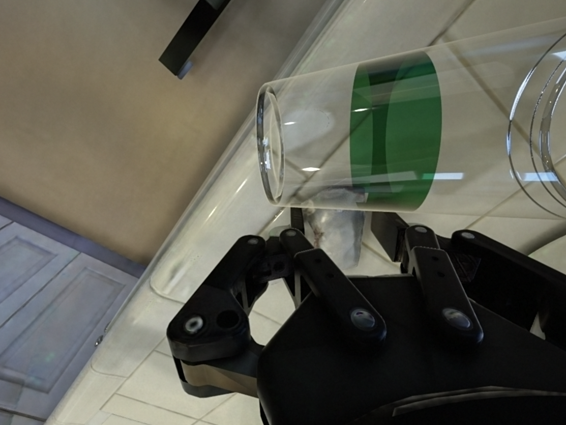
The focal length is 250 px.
Query: Which is further off, the clear container at (545, 97) or pixel (355, 264)?
Result: Pixel (355, 264) is more distant.
Query: The clear container at (545, 97) to pixel (560, 288), how far?
Result: Best guess: 6.0 centimeters.
Query: Camera-wise, pixel (520, 264) or pixel (106, 85), which is closer?
Result: I'd say pixel (520, 264).
Query: Of pixel (550, 237) and pixel (12, 143), which lies nearer to the camera?
Result: The closer one is pixel (550, 237).
